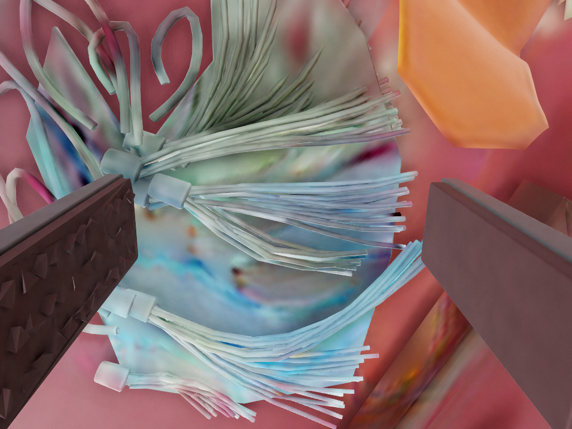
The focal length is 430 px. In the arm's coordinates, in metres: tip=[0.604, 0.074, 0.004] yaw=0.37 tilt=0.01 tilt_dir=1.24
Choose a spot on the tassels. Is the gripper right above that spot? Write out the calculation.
Tassels: pixel (220, 286)
Spot straight below the gripper: (281, 194)
Error right in the image ≈ -0.019 m
Error up in the image ≈ -0.032 m
Image right, in the arm's axes = (cos(yaw), sin(yaw)) = (cos(0.37), sin(0.37)) = (0.932, 0.362)
Image up, in the arm's axes = (-sin(yaw), cos(yaw)) = (-0.362, 0.932)
Move = error right × image right + error up × image up = -0.019 × (0.932, 0.362) + (-0.032) × (-0.362, 0.932) = (-0.006, -0.037) m
Target = tip + move = (0.604, 0.074) + (-0.006, -0.037) = (0.598, 0.037) m
Length of the move = √((-0.006)² + (-0.037)²) = 0.037 m
Lined up (within 0.02 m)? 0.037 ≥ 0.02, so no
